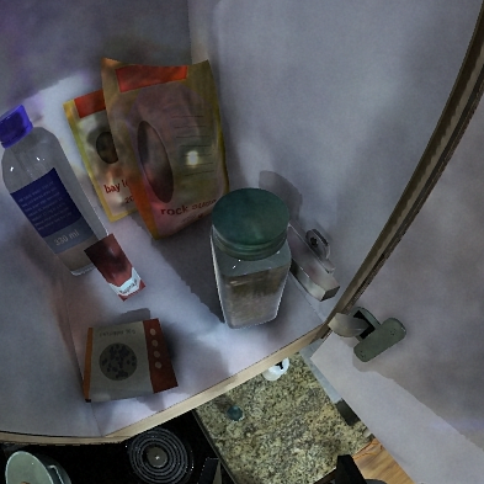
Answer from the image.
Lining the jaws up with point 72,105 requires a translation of 20.3 cm left and 29.0 cm up.
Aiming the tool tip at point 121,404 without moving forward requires 12.9 cm left and 0.8 cm up.
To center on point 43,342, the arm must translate left.
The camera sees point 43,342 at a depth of 15.5 cm.
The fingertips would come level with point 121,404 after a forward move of 5.4 cm.
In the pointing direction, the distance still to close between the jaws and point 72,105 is 2.6 cm.
